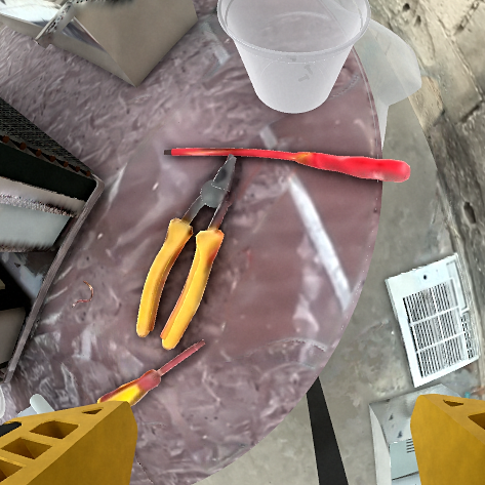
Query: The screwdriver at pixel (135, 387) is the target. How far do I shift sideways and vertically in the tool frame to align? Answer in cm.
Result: You'd move 14.2 cm left and 15.3 cm down.
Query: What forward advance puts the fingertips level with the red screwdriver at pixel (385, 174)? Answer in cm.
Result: I'd say 23.9 cm.
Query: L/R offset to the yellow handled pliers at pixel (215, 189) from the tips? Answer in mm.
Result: From here, 53 mm left.
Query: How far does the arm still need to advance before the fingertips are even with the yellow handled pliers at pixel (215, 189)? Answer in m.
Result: 0.247 m more.
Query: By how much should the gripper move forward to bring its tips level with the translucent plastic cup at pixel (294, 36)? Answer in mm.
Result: 285 mm forward.
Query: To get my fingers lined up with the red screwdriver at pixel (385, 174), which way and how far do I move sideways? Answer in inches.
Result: 4.4 in right.
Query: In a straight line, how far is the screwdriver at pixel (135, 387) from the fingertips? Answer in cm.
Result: The gap is 27.6 cm.
